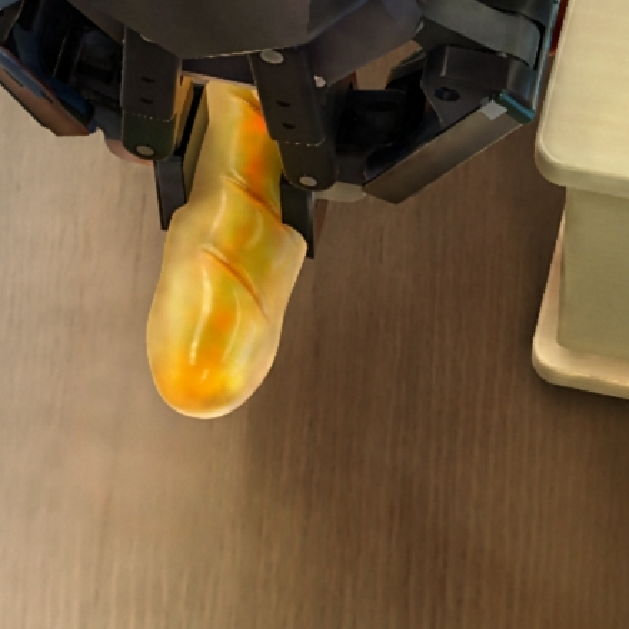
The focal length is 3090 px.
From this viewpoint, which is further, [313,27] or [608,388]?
[608,388]

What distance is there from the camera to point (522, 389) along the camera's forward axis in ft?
2.526

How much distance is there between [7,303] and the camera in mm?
786

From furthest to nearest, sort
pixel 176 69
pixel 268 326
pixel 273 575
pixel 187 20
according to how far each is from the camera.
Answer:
pixel 273 575 → pixel 268 326 → pixel 176 69 → pixel 187 20

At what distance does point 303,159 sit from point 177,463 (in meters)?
0.118

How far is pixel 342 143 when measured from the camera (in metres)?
0.679

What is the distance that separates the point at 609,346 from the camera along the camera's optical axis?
2.483 ft

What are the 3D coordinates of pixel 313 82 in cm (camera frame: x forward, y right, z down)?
(64.6, 0.0, -4.9)

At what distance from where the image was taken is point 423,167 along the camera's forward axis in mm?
665

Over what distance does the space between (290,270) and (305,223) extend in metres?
0.012

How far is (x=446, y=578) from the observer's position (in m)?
0.748

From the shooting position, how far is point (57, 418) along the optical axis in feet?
2.529

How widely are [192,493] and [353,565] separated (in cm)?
4.4

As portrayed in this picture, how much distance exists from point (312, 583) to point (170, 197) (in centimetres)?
10.5

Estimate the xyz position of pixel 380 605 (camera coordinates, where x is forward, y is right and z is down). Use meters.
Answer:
(0.746, 0.016, 0.070)

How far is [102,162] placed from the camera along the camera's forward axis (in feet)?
2.635

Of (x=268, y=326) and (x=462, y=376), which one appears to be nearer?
(x=268, y=326)

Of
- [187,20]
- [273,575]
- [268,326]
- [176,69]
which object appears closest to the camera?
[187,20]

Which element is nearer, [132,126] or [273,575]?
[132,126]

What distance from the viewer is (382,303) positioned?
30.79 inches

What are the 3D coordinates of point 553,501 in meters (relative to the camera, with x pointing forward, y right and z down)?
(0.756, 0.059, 0.046)

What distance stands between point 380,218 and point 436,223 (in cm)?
1.4

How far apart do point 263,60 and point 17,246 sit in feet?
0.575
